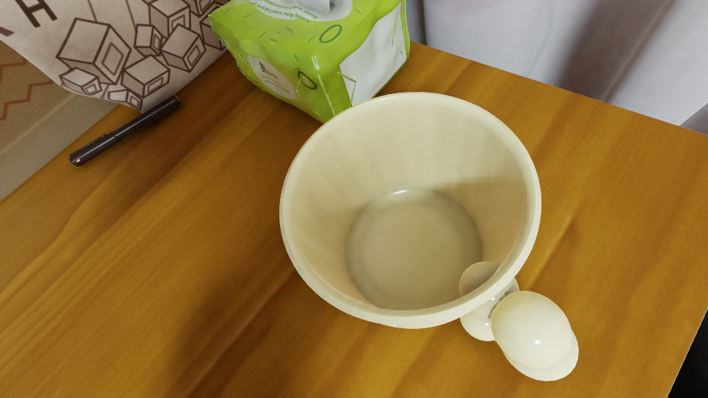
[INFO] measured depth of the black pen near (152,113): 30 cm
[INFO] straight-line distance pixel (683,274) to the black pen near (152,113): 41 cm
[INFO] the cream mug near (445,226) distance from lens: 18 cm
[INFO] depth of pixel (567,3): 29 cm
